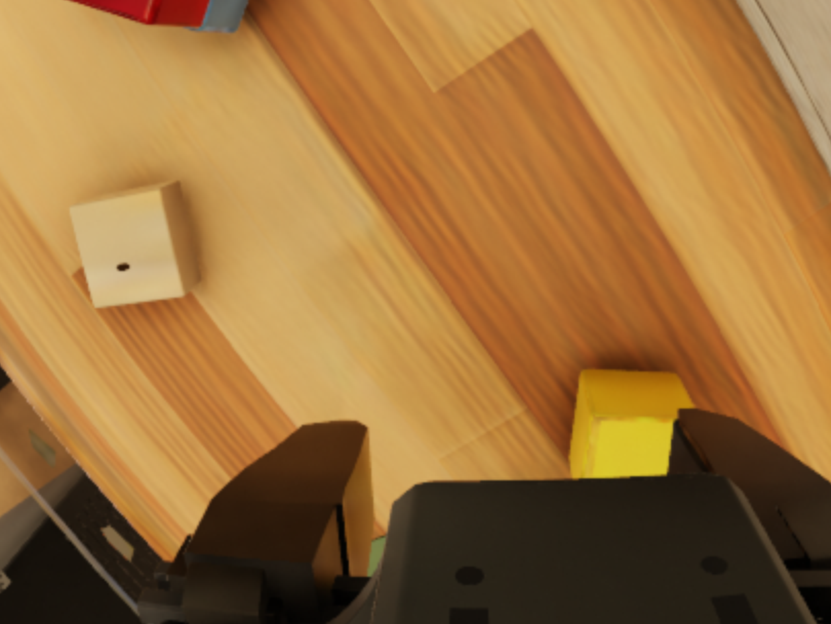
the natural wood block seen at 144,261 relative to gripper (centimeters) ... left: 9.6 / up: 1.9 / forward: 6.6
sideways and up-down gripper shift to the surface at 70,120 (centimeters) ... left: 12.3 / up: 5.6
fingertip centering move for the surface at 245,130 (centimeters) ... left: 6.9 / up: 5.1
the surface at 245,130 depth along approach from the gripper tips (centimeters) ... 7.9
